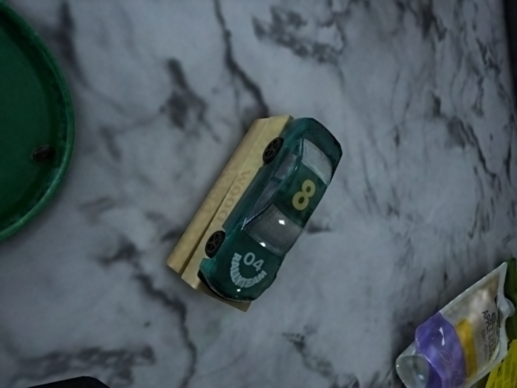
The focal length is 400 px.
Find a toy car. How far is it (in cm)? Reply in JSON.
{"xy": [312, 152], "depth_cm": 14.3}
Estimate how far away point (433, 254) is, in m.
0.262
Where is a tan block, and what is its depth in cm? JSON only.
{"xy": [188, 250], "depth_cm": 15.5}
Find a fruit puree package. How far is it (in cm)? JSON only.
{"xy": [462, 326], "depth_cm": 24.4}
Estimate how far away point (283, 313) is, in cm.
20.1
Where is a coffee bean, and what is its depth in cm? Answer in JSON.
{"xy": [45, 150], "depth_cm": 13.3}
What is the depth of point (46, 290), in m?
0.143
